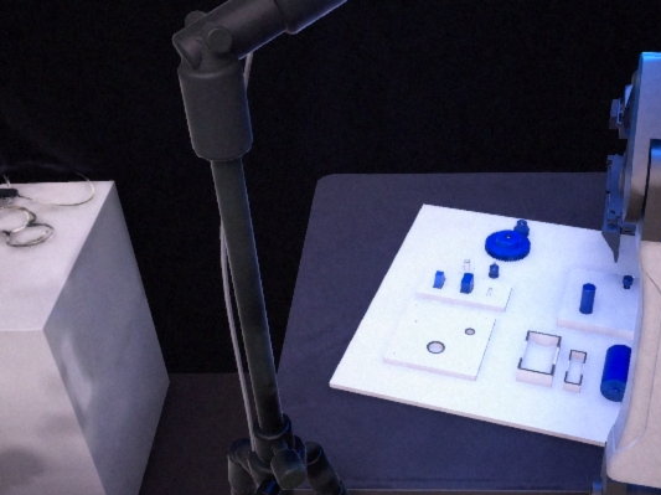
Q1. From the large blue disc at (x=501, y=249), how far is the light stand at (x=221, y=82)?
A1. Around 68.9 centimetres

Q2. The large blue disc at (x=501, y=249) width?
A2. Around 6.1 centimetres

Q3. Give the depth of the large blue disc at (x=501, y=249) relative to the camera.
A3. Around 111.6 centimetres

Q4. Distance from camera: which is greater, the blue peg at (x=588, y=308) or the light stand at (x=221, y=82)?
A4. The blue peg

